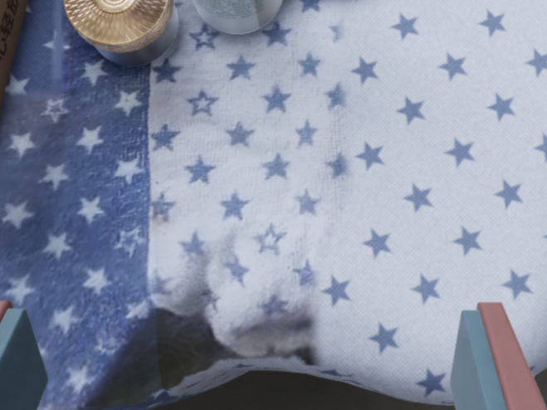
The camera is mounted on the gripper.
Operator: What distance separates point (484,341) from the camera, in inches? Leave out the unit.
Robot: 4.6
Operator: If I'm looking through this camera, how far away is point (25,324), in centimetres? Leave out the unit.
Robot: 12.8
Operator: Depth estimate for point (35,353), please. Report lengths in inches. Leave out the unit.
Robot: 5.2
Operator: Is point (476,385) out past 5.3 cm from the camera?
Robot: yes
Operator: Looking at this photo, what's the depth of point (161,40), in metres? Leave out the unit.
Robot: 0.364
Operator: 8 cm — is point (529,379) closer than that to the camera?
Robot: no
